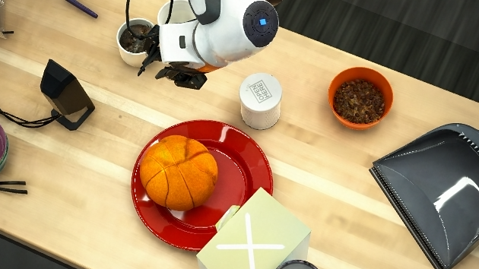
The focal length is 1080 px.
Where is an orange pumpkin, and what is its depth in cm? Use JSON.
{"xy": [182, 185], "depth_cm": 191.1}
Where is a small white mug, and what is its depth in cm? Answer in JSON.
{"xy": [134, 61], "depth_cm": 209.7}
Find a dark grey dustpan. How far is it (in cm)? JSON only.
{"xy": [449, 189], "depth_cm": 197.4}
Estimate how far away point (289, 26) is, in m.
3.281
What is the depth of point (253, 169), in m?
2.007
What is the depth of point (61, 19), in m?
2.170
